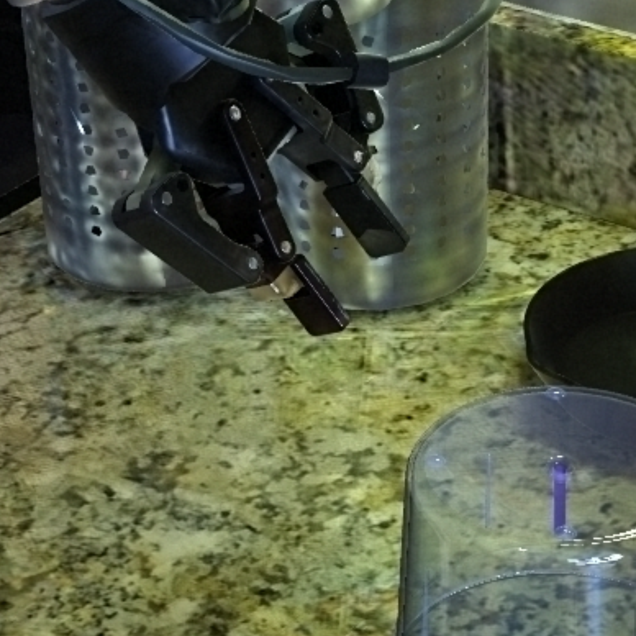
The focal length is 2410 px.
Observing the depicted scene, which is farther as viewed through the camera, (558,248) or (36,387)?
(558,248)

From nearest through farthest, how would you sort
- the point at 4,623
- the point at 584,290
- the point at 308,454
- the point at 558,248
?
1. the point at 4,623
2. the point at 308,454
3. the point at 584,290
4. the point at 558,248

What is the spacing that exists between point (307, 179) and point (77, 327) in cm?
14.2

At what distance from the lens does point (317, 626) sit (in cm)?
100.8

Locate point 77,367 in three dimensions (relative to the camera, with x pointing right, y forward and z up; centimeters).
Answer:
(-12.0, 119.6, -2.5)

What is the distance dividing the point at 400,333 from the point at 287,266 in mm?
264

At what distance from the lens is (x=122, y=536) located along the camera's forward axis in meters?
1.069

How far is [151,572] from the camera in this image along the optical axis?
3.429ft

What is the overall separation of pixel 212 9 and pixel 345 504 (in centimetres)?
32.2

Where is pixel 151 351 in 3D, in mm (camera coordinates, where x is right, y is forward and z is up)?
(-84, 1207, -17)

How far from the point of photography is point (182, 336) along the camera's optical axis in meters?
1.218

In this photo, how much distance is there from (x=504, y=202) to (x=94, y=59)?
1.489 ft

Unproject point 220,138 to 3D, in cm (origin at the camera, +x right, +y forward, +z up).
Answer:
(-3.8, 93.7, 7.0)

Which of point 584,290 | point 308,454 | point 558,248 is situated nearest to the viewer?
point 308,454

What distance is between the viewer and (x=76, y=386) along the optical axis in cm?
118.1

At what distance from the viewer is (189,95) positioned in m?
0.929

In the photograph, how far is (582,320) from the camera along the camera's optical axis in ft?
3.927

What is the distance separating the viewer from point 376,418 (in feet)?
3.756

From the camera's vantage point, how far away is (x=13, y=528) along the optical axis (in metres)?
1.078

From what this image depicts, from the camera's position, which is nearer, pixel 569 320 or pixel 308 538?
pixel 308 538

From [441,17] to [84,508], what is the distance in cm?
29.2

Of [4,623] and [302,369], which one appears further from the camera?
[302,369]

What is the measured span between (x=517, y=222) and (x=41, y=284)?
0.260 meters
